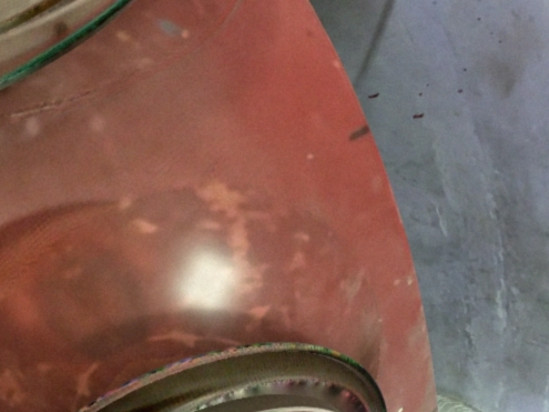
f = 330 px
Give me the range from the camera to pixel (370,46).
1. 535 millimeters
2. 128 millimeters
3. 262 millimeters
1
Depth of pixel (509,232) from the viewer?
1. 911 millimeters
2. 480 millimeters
2
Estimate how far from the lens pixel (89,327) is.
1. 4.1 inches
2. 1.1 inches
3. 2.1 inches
1
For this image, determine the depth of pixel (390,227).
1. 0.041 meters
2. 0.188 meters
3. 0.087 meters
2
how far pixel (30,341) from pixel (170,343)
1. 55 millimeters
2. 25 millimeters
1
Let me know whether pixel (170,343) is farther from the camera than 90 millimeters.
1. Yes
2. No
1
